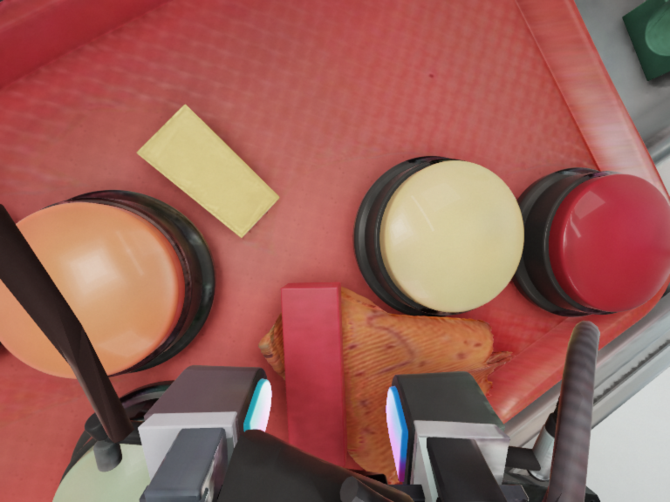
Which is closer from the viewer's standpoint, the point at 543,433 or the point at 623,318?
the point at 543,433

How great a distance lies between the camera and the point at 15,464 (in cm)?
15.0

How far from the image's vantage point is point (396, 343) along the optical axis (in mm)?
154

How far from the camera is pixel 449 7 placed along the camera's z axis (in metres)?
0.17

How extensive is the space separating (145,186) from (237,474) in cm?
15.2

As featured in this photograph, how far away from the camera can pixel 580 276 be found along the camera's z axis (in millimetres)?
150

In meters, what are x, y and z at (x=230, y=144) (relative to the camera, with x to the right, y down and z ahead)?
(-0.054, -0.055, 0.158)

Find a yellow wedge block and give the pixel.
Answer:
[186, 144]

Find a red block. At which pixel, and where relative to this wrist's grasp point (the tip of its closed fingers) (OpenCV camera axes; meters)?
(309, 347), offset (-0.010, -0.004, 0.029)

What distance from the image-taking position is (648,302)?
18.1cm

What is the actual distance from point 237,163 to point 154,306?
0.242 feet

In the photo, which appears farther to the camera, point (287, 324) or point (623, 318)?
point (623, 318)

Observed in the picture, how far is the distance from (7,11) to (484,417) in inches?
9.44

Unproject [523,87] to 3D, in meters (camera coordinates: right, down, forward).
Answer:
(0.112, -0.097, 0.181)

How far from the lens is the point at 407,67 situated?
17.0cm

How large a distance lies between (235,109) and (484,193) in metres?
0.13

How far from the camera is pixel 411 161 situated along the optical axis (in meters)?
0.16

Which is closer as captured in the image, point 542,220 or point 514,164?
point 542,220

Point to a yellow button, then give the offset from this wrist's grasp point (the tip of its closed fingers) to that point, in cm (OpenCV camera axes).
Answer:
(423, 231), offset (4.1, -6.0, 1.3)

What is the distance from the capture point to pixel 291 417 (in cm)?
15.3
